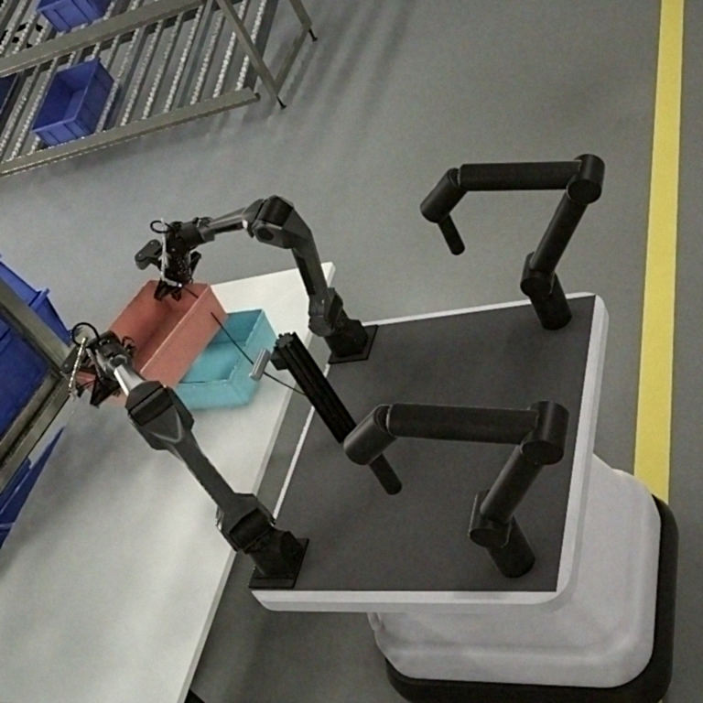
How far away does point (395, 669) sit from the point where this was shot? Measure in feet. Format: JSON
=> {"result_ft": 7.9}
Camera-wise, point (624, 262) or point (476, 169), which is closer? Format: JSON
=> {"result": "point (476, 169)"}
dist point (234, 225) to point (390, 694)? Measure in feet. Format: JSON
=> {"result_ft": 4.1}
